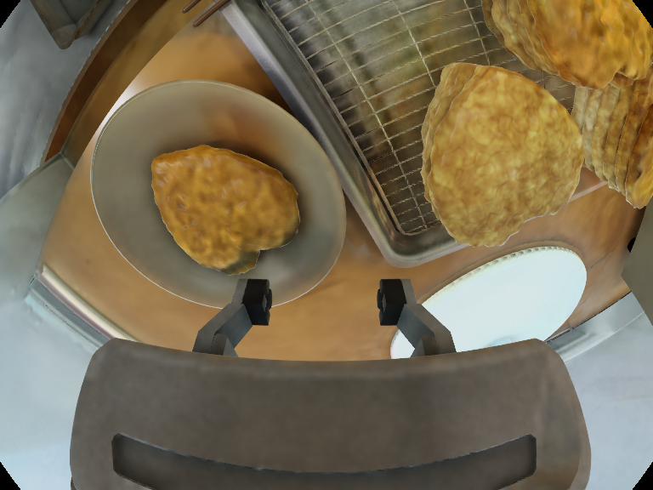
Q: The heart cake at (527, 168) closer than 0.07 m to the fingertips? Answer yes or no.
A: no
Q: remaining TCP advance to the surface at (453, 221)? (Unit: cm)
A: Still 4.9 cm.
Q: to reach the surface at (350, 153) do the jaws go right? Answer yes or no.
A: yes
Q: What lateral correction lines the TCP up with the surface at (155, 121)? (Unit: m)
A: Looks like 0.119 m to the left.
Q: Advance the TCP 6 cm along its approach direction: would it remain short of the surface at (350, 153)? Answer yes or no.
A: yes
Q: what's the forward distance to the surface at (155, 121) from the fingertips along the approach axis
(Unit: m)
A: Around 0.082 m to go.
